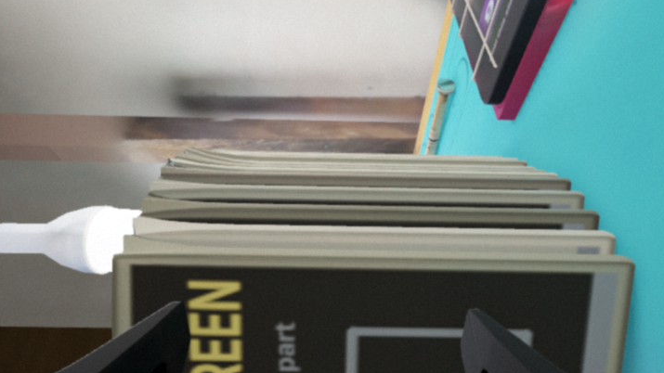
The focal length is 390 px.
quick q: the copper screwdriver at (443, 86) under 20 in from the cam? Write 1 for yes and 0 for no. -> 1
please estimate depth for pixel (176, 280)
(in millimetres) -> 123 mm
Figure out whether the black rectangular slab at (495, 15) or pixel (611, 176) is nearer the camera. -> Pixel (611, 176)
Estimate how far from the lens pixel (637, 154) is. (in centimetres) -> 12.2 cm
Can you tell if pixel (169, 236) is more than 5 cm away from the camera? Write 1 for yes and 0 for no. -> 1
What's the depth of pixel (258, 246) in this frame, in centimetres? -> 13.1 cm
